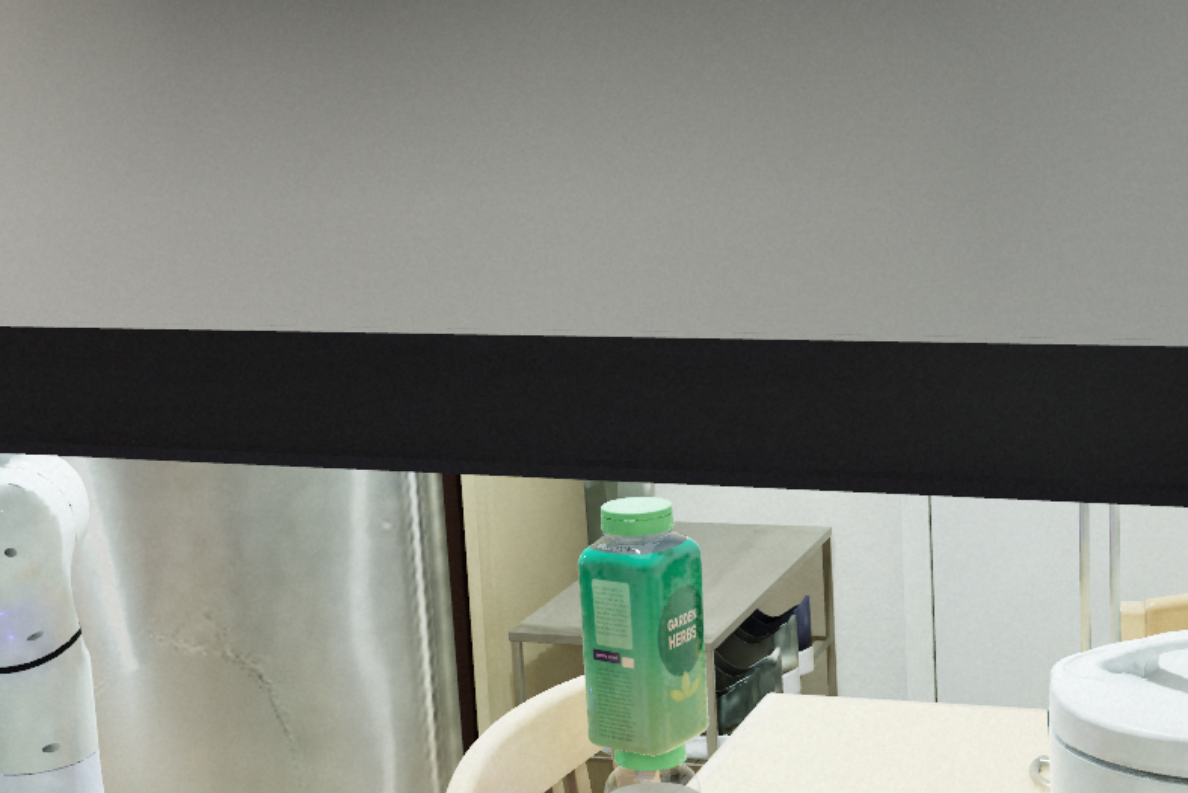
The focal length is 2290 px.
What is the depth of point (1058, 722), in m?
1.676
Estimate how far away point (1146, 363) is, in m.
0.683
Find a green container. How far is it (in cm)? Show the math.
Position in the image: (637, 633)
Edges: (638, 536), (648, 754)
Apparent size = sqrt((648 - 638)^2 + (754 - 536)^2) = 218 px
Actual size ≈ 17.5 cm
Depth = focal length * actual size / apparent size = 2290 * 17.5 / 218 = 183.8 cm
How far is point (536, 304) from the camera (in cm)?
74.9
